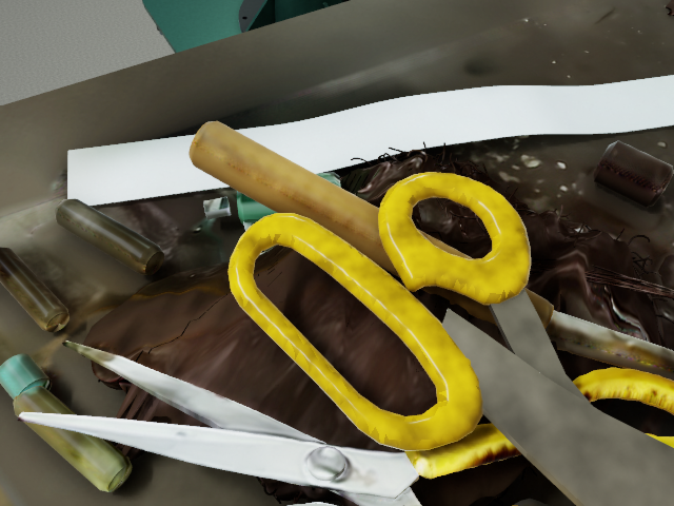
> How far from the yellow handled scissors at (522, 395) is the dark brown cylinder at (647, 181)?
~17.5 cm
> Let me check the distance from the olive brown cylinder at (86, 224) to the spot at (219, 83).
~12.7 cm
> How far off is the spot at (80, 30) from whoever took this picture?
~156.3 cm
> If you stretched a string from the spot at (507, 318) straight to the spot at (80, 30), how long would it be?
~159.9 cm
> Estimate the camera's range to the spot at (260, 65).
~39.3 cm
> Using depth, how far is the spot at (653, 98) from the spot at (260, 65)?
~23.6 cm
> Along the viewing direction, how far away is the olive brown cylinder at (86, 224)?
~30.2 cm
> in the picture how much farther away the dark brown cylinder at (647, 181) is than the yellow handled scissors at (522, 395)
~12.1 cm
